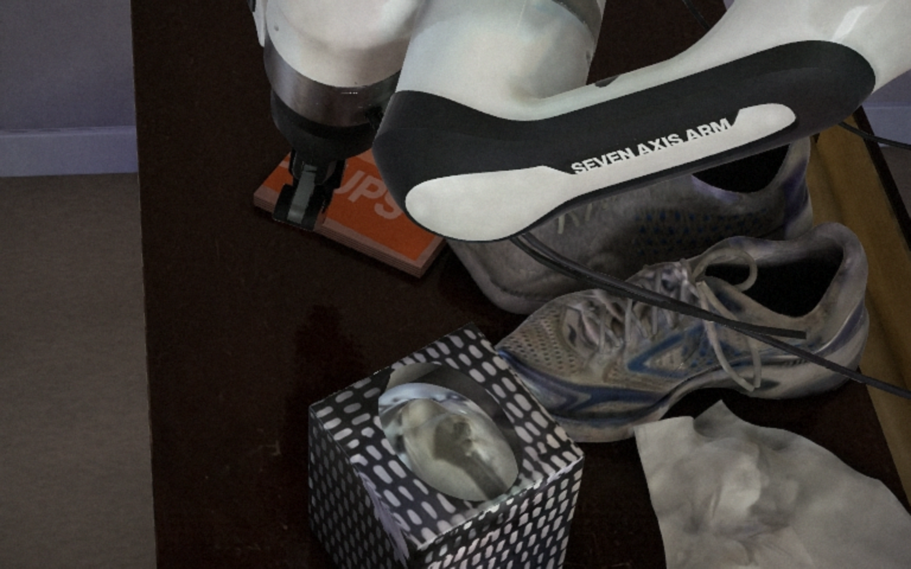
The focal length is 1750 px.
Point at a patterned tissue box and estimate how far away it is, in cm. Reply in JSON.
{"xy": [435, 448], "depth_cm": 98.8}
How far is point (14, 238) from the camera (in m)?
2.264
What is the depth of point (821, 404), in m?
1.182
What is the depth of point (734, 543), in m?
1.090
